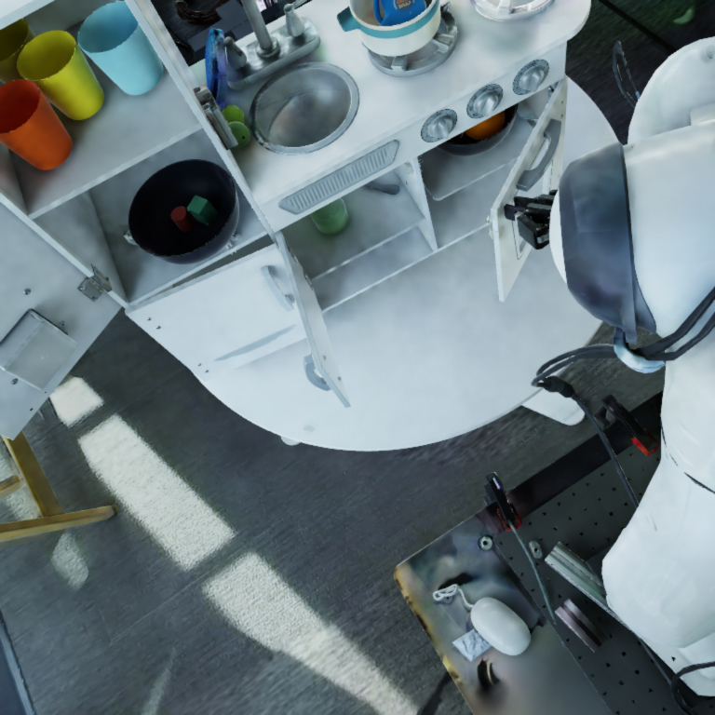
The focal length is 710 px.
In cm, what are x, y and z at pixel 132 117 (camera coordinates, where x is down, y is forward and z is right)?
(-29.8, 88.8, -28.0)

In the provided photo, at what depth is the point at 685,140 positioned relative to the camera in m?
0.401

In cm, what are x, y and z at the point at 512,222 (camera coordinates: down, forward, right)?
(-21.0, 111.4, 24.2)

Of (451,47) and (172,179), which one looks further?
(172,179)

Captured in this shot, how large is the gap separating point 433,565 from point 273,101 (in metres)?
0.736

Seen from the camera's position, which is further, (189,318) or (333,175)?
(189,318)

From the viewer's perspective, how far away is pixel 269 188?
998mm

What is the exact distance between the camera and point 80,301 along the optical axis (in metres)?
1.013

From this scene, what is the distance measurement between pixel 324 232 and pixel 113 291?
1.284 ft

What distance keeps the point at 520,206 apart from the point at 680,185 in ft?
2.188

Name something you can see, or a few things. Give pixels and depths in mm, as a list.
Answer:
- sink basin [303,98]: 1100 mm
- black bowl [170,249]: 1097 mm
- crumpled white square [470,640]: 987 mm
- yellow cup [53,78]: 828 mm
- orange cup [34,119]: 812 mm

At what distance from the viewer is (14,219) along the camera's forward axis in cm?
86.2

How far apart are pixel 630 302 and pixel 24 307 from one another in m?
0.795

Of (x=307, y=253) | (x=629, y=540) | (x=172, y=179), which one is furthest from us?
(x=307, y=253)

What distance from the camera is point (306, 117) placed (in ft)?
3.633

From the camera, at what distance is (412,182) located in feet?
3.876

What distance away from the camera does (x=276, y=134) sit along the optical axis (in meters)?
1.086

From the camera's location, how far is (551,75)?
1051 mm
